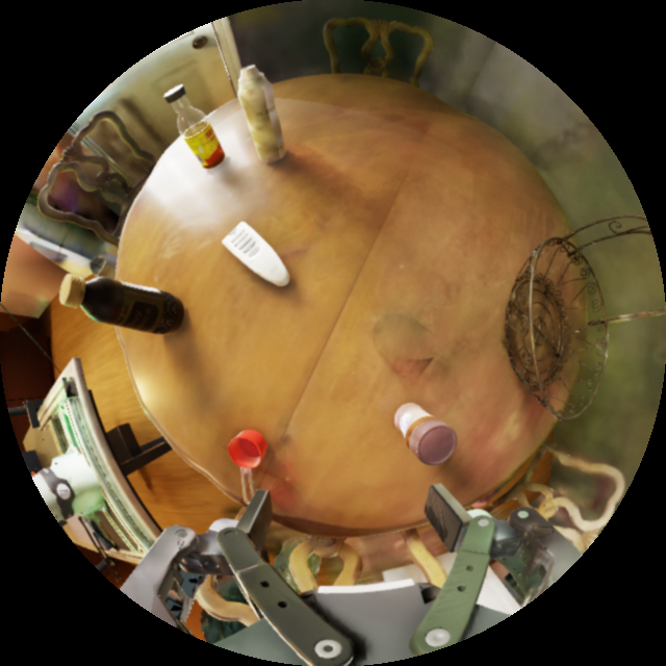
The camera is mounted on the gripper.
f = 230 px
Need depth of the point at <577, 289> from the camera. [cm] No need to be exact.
34 centimetres

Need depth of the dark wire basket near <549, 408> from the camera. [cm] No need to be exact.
21 centimetres

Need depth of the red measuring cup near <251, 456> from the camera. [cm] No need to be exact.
31 centimetres

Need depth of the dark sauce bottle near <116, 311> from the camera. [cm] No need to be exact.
18 centimetres

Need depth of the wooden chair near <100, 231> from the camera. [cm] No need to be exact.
51 centimetres

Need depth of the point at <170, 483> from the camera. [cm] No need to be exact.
100 centimetres

